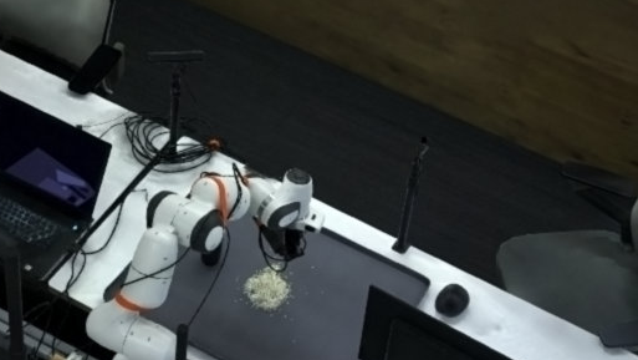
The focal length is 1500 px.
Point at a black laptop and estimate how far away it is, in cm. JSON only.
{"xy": [39, 183], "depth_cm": 458.0}
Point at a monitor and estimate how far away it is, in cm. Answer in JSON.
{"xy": [422, 349], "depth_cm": 395.9}
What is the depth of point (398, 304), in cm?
394.1
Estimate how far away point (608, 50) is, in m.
5.526
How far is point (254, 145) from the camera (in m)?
5.930
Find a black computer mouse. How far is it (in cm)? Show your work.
Position in the image: (444, 305)
Edges: (441, 314), (462, 287)
Apparent size = √((462 - 441)² + (314 - 287)²) = 34 px
Actual size ≈ 10.8 cm
Depth = focal length × actual size / apparent size = 1500 × 10.8 / 34 = 476.5 cm
